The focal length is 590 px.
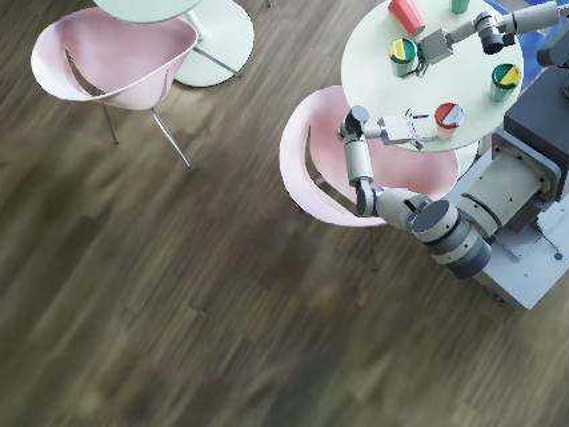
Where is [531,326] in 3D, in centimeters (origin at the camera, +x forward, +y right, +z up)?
(238.5, 100.1, -45.7)

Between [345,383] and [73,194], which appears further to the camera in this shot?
[73,194]

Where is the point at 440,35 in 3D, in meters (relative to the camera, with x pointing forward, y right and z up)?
(1.835, 0.487, 0.555)

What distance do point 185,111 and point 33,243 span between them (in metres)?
0.977

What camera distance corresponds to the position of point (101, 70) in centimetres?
253.9

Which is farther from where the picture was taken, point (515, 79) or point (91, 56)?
point (91, 56)

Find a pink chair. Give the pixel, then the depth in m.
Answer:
[128, 78], 2.522 m

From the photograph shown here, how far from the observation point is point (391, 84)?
2.003 m

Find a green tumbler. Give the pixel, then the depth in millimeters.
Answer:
(500, 95), 1861 millimeters

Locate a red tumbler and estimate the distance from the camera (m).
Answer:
(416, 23), 1.965 m

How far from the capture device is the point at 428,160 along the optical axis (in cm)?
216.8

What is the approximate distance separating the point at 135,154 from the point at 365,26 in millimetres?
1353

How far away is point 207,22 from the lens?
293.0 centimetres

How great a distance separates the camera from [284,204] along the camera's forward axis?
2689mm

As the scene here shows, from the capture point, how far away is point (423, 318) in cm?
246.7

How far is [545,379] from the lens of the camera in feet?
7.645

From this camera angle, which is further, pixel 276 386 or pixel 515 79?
pixel 276 386

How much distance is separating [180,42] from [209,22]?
524mm

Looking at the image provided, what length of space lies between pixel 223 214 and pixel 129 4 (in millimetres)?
979

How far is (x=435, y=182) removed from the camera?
2.100 metres
